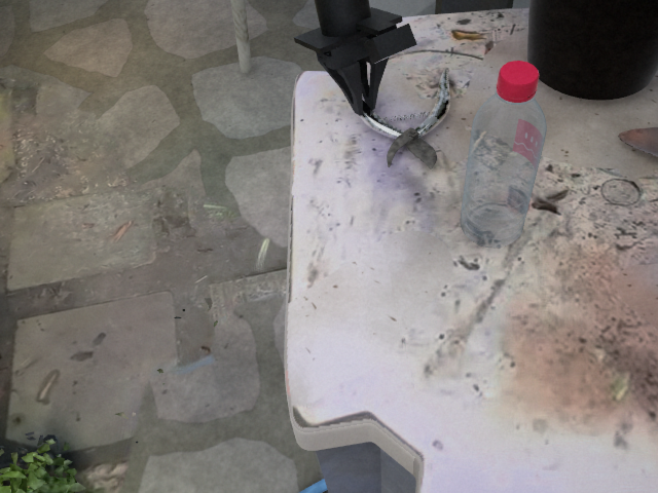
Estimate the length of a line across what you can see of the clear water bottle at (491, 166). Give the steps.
Real size ≈ 6.1 cm
Opposite edges: (466, 163), (536, 172)
Size in pixels = sqrt((536 - 466)^2 + (172 - 163)^2) = 71 px
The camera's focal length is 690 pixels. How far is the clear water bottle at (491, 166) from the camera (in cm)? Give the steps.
Distance from the camera = focal length * real size / size in pixels = 690 * 6.1 / 71 = 59.3 cm
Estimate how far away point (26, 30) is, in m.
2.173
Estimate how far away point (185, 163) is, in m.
1.760
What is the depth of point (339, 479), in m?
0.693
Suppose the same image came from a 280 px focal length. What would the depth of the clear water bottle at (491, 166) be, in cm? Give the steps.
Distance from the camera = focal length * real size / size in pixels = 280 * 6.1 / 71 = 24.1 cm
